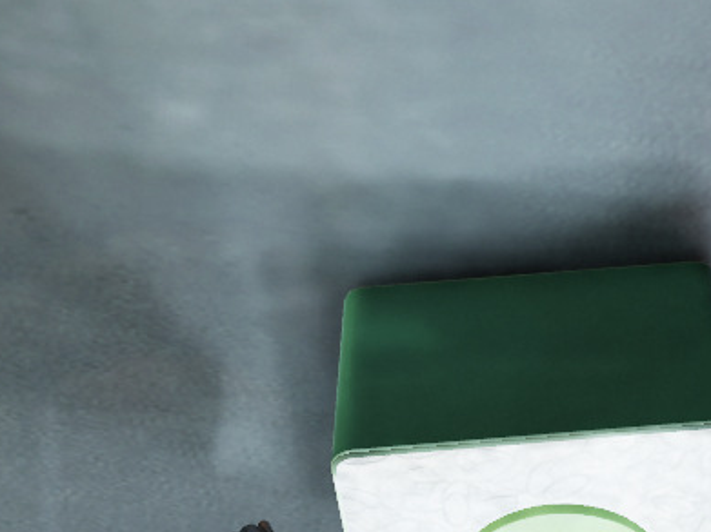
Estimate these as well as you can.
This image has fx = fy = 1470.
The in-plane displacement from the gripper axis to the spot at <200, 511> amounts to 42 mm left and 11 mm down.
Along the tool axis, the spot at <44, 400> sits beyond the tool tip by 16 mm.
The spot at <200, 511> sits 49 mm from the gripper's fingertips.
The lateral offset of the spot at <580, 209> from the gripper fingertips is 1 mm left.
